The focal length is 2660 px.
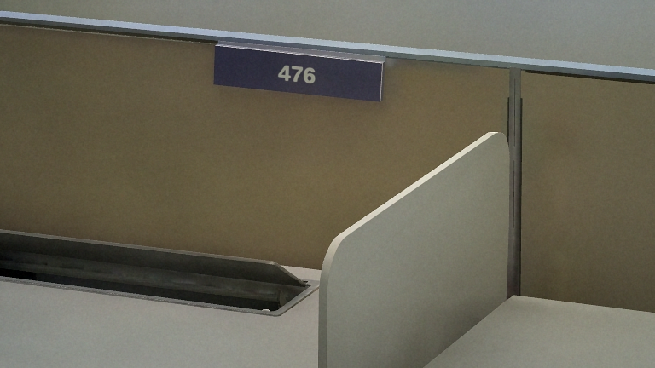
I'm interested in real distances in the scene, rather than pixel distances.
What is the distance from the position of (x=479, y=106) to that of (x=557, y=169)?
4.71 inches

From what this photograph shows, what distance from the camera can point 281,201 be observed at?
328.8 centimetres

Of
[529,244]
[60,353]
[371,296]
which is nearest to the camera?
[371,296]

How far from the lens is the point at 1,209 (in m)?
3.440

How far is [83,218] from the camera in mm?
3398

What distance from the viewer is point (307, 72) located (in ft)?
10.564

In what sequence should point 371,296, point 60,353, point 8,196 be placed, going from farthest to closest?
point 8,196
point 60,353
point 371,296

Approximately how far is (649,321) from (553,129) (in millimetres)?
254

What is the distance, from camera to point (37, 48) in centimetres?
336.2

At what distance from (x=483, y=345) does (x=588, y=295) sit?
229 mm

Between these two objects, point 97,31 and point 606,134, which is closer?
point 606,134

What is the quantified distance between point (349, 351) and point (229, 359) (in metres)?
0.258

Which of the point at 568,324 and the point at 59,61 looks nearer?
the point at 568,324

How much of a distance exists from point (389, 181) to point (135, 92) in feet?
1.147

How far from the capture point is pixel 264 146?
327.8cm

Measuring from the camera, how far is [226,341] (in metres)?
2.995

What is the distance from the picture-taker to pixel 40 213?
342.0cm

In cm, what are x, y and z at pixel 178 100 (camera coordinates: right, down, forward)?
(-18.5, -10.5, 330.6)

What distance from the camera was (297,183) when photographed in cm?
327.4

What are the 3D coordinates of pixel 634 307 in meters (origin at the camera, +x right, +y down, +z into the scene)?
(0.364, 0.147, 3.149)

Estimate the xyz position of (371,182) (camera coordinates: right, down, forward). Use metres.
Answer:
(0.053, -0.002, 3.236)

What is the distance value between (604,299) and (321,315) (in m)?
0.610

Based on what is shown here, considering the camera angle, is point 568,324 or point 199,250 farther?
point 199,250
